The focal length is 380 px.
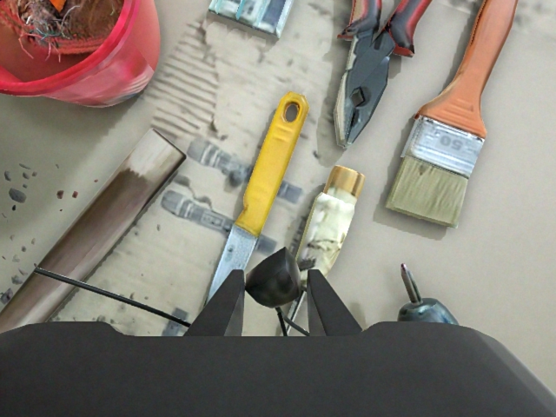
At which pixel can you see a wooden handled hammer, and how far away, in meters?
(109,216), 0.271 meters

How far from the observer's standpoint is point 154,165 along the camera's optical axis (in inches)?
10.66

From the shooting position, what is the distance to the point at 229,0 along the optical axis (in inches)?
11.52

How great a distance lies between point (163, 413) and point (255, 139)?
283 mm

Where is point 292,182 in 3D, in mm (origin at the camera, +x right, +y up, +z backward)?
(11, 20, -294)

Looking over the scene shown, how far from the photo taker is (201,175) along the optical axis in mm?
295

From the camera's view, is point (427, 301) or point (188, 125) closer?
point (427, 301)

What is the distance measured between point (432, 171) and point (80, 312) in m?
0.289

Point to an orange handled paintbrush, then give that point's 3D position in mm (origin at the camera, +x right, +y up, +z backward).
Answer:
[449, 130], at (126, 57, -278)

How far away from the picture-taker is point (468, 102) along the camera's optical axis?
27.9 centimetres

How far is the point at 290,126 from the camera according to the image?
0.281m

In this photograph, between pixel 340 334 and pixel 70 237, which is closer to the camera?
pixel 340 334

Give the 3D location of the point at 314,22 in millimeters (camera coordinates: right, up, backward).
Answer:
(29, 146, -296)

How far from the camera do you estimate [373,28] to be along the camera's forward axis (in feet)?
0.913

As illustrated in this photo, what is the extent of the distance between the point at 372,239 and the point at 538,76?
17.9cm

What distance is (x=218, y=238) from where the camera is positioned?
0.964ft

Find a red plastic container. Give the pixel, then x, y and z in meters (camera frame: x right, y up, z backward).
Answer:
[120, 62], at (-0.097, 0.089, -0.232)

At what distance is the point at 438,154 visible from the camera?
27.8cm

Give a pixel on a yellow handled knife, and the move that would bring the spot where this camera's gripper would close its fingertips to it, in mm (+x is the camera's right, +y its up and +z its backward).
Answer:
[268,156], offset (-4, 65, -141)

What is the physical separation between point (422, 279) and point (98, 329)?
0.294 metres

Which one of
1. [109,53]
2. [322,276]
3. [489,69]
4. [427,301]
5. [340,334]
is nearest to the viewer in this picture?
[340,334]
